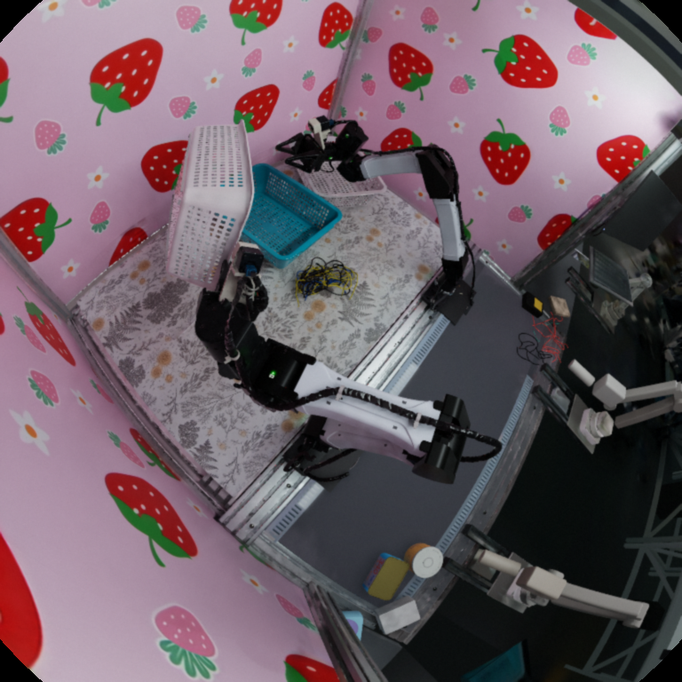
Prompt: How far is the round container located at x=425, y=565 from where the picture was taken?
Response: 57.7 centimeters.

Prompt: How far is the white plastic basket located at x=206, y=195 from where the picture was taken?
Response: 40.3 centimeters.

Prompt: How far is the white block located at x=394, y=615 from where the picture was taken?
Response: 52.4 centimeters.

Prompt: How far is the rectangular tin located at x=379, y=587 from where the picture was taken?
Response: 54.7 centimeters.

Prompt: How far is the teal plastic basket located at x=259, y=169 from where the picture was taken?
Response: 88.2 centimeters.

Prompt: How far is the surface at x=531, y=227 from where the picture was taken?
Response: 89.4 centimeters.

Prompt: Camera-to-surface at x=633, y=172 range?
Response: 49.8 centimeters.

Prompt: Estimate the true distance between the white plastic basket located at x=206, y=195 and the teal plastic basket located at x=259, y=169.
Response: 59.0 centimeters.

